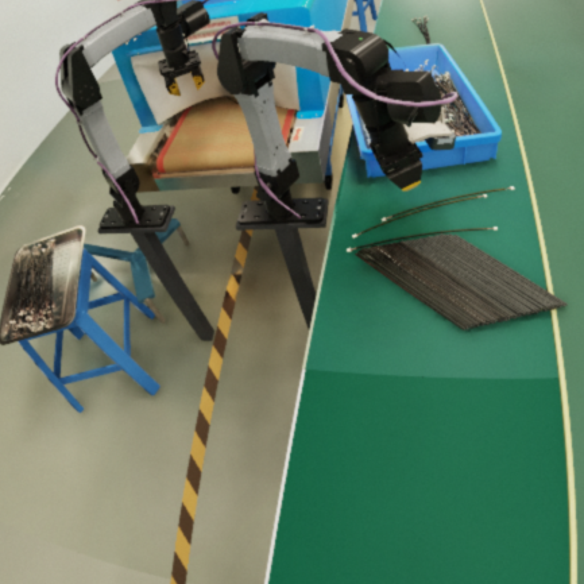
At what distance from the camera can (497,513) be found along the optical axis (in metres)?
0.508

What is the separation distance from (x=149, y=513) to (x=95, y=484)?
8.86 inches

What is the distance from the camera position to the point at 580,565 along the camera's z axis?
1.428 feet

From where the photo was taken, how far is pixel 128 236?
6.616 ft

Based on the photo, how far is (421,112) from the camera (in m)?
0.567

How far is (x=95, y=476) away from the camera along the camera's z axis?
4.561 ft

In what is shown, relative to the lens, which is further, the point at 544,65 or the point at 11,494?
the point at 11,494

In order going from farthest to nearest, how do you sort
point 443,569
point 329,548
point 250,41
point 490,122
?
point 490,122
point 250,41
point 329,548
point 443,569

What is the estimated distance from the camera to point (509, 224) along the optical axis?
0.764 m

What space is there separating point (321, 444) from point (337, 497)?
0.255 feet

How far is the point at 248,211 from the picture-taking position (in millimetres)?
1074

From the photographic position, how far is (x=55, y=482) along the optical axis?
1.396 metres

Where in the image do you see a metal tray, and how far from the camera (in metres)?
(64, 270), 1.307 metres

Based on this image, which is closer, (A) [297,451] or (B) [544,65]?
(A) [297,451]

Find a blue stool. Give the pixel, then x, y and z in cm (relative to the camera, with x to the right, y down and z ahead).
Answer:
(78, 323), at (-59.9, 9.9, 122.1)

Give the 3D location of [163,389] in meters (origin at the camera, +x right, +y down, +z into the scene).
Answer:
(-0.441, 0.335, 1.539)

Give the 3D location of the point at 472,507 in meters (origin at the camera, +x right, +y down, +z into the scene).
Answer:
(0.217, 0.283, 0.521)

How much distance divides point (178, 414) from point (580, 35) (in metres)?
1.825

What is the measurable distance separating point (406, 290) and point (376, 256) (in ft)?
0.265
